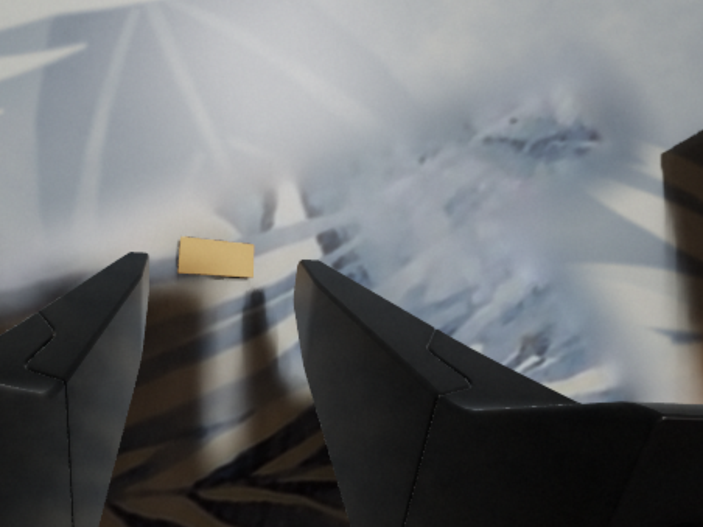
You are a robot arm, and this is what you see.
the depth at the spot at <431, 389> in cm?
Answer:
I'd estimate 6.5 cm.
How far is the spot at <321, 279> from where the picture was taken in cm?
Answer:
Estimated at 9.6 cm.
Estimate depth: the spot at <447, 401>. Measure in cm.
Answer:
6.3 cm from the camera.
